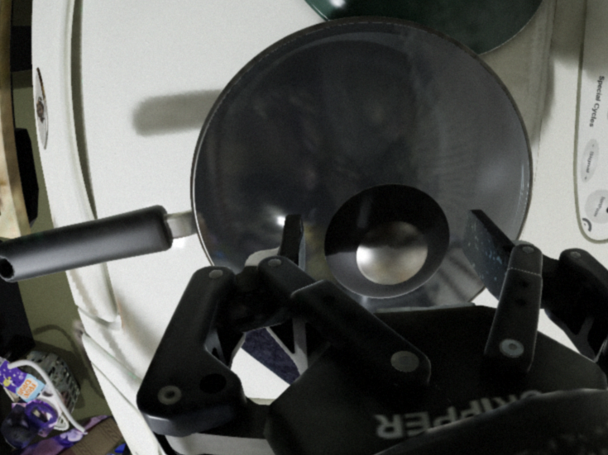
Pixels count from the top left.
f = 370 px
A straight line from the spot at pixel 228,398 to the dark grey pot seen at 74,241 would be 17.6 centimeters long.
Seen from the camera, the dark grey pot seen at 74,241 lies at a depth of 19.6 centimeters.
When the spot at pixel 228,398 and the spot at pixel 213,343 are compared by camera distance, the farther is the spot at pixel 213,343.
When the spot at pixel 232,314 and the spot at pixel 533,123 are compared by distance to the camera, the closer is the spot at pixel 232,314.
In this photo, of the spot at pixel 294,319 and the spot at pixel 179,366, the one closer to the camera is the spot at pixel 179,366.
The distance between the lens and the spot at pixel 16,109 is 112.7 centimeters.
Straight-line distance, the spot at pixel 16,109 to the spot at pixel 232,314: 158.7 centimeters.
